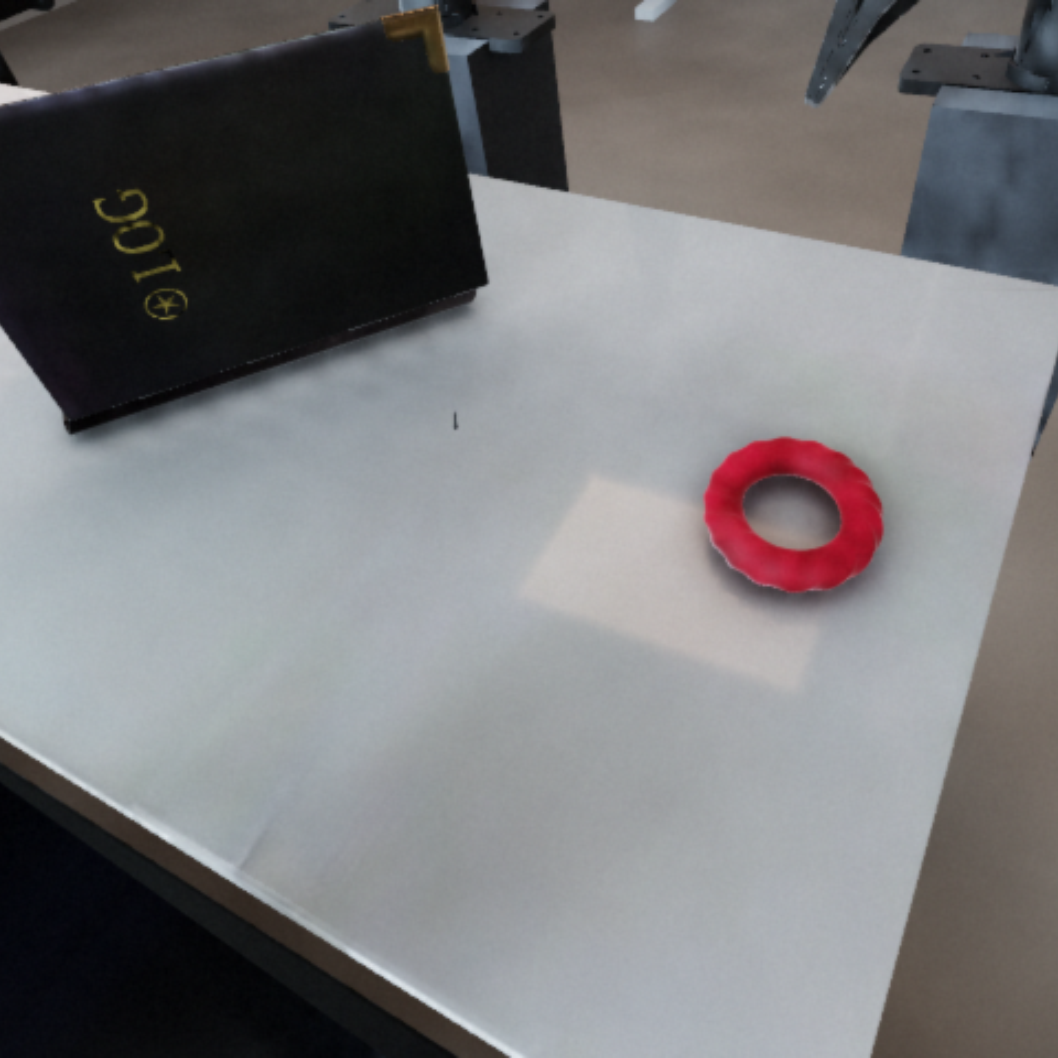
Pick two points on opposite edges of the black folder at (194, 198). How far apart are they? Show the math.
Real span ≈ 15.5 cm
Opposite edges: (165, 68), (235, 380)
Apparent span = √((235 - 165)² + (380 - 68)²) = 320 px
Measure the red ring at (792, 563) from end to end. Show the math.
Real span ≈ 7.3 cm
Opposite edges: (703, 514), (883, 514)
Apparent span = 883 - 703 = 180 px
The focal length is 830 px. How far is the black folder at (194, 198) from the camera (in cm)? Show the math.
Distance from the camera = focal length × real span / apparent span = 830 × 15.5 / 320 = 40.2 cm
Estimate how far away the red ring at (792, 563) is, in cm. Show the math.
Distance from the camera = focal length × real span / apparent span = 830 × 7.3 / 180 = 33.7 cm
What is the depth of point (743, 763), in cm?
28.9
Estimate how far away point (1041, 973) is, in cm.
89.4
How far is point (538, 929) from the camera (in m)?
0.257
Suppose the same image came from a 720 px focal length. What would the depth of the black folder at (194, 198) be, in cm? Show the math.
Distance from the camera = focal length × real span / apparent span = 720 × 15.5 / 320 = 34.9 cm
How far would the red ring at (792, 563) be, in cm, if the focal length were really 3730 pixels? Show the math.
Distance from the camera = focal length × real span / apparent span = 3730 × 7.3 / 180 = 151.3 cm
